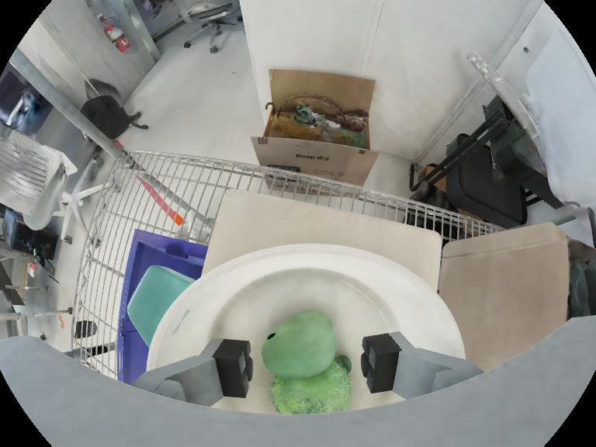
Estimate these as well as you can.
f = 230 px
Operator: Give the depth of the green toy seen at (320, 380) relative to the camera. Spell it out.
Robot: Ninety millimetres.
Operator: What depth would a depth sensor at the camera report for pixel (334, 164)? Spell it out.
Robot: Eight hundred sixty-nine millimetres.
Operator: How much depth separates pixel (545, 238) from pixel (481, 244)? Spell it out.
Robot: One hundred one millimetres.
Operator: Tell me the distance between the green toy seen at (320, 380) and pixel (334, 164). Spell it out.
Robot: Eight hundred forty-seven millimetres.
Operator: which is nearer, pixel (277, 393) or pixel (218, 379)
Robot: Pixel (218, 379).
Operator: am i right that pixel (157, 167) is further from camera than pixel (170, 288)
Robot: Yes.
